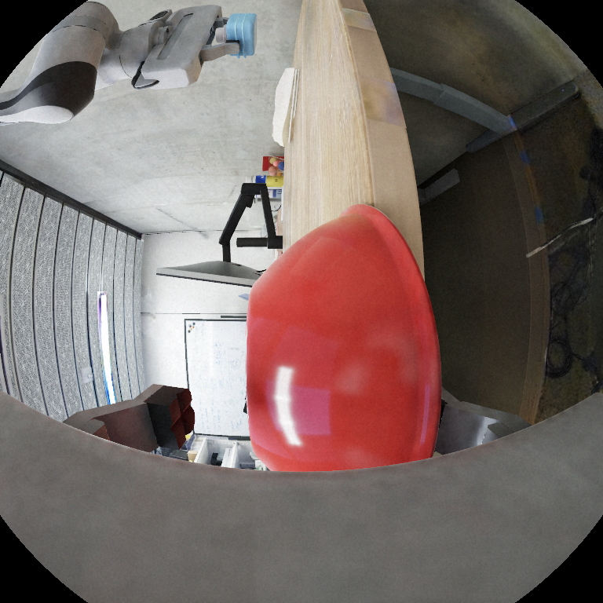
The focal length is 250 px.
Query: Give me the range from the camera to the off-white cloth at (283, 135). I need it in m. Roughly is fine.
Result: 0.46 m
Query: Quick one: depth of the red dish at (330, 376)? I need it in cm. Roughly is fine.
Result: 7 cm
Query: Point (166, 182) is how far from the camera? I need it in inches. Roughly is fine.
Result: 53 in
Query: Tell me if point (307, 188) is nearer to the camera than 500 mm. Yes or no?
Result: yes
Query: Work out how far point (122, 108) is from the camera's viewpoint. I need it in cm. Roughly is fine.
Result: 62 cm
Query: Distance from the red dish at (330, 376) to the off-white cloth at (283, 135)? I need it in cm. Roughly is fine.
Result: 54 cm
